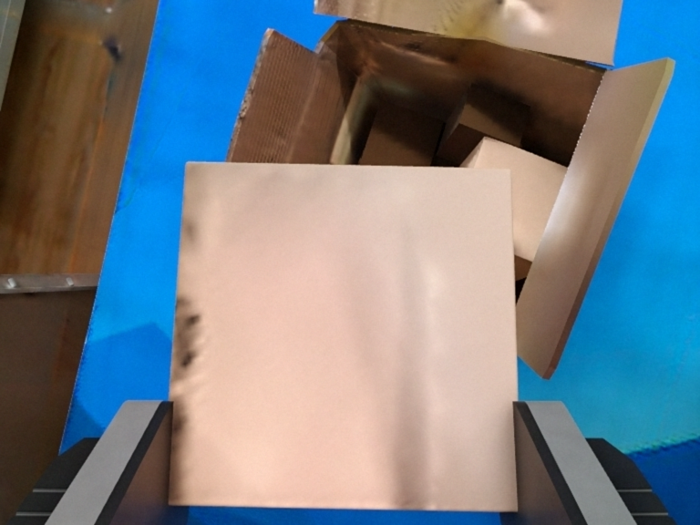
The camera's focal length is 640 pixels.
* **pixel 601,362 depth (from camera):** 361 mm
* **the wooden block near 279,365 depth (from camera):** 90 mm
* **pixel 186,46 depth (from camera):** 472 mm
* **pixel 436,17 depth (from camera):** 269 mm
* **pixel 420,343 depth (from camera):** 91 mm
